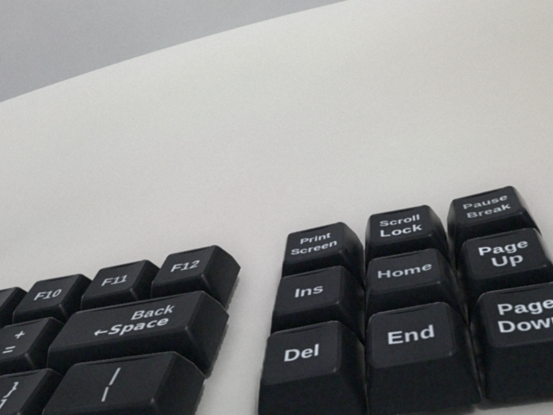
Determine whether point <208, 343> is located at a distance greater than 30 cm from the camera. Write 1 for yes and 0 for no. -> 0
What's the length of the vector from point <268, 23> to point <208, 343> (cm)? -> 36.6 cm.
Checking: how far is point <487, 33> from my camera right now (cm)? -> 29.1 cm.
Find the depth of point <185, 82>. Use cm. -> 38.2 cm.
i need the depth for point <268, 23>
Use cm. -> 46.7 cm.
Camera distance of point <152, 83> (cm)? -> 40.4 cm.
